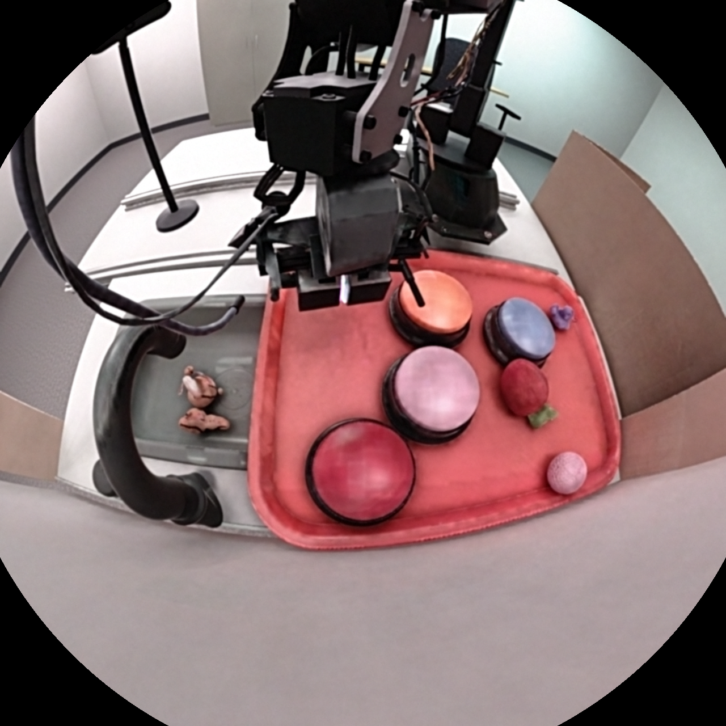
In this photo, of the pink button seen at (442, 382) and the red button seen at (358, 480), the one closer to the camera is the red button.
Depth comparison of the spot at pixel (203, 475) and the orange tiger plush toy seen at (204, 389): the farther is the orange tiger plush toy seen at (204, 389).
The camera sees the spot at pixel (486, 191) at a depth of 26.7 cm.
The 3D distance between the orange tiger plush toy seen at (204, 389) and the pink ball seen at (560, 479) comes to 36.6 cm.
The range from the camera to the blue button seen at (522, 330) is 25.2 cm.
